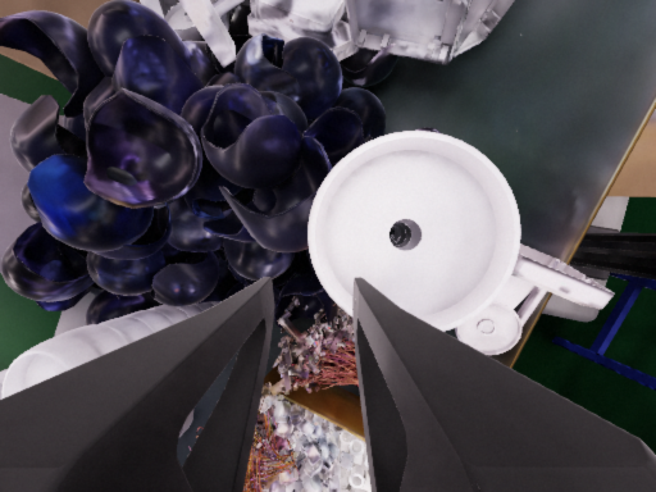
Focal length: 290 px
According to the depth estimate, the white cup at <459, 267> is 0.14 m from the camera.
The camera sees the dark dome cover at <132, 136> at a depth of 0.31 m.
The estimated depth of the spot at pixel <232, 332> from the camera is 0.06 m.
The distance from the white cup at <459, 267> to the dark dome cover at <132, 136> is 0.34 m.
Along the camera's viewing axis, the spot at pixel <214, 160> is 0.27 m out.
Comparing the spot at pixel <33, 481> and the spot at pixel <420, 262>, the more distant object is the spot at pixel <420, 262>.
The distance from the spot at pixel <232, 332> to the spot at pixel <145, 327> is 0.36 m.
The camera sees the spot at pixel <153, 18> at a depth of 0.32 m.
